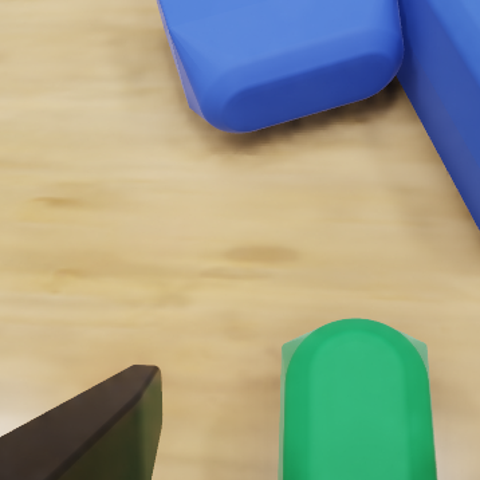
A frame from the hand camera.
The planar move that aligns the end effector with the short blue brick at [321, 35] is 0 centimeters left and 5 centimeters up.
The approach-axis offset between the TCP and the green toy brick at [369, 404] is 2 centimeters.
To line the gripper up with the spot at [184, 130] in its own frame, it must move 2 centimeters up.
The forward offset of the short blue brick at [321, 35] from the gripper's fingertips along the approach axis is 11 centimeters.
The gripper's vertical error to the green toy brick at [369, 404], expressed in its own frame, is 1 centimeter down.
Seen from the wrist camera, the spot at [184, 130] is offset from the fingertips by 4 centimeters left.
